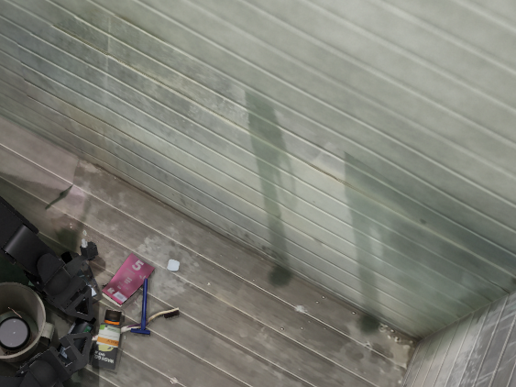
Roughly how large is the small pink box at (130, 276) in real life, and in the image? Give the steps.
Real size: about 10.7 cm
Edges: (108, 300), (143, 262)
Size in the image = sqrt((143 - 108)^2 + (300 - 262)^2) = 52 px
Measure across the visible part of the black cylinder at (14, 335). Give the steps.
Real size: about 6.7 cm
Edges: (6, 318), (21, 349)
Size in the image = sqrt((21 - 6)^2 + (349 - 318)^2) = 34 px
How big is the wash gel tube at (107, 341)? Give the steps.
Real size: about 9.0 cm
Edges: (103, 367), (110, 323)
Size in the image = sqrt((110 - 103)^2 + (367 - 323)^2) = 45 px
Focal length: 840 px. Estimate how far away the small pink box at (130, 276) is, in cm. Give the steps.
Distance = focal length * real size / size in the image = 840 * 10.7 / 52 = 172.8 cm
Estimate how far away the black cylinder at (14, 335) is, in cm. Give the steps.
Distance = focal length * real size / size in the image = 840 * 6.7 / 34 = 165.5 cm
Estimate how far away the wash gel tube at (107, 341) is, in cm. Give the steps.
Distance = focal length * real size / size in the image = 840 * 9.0 / 45 = 168.0 cm
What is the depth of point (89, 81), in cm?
150.4
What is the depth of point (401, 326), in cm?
175.3
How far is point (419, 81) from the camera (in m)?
1.054
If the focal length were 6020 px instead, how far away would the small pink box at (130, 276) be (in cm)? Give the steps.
Distance = focal length * real size / size in the image = 6020 * 10.7 / 52 = 1238.7 cm
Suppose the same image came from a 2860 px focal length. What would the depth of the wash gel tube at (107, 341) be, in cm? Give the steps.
Distance = focal length * real size / size in the image = 2860 * 9.0 / 45 = 572.0 cm
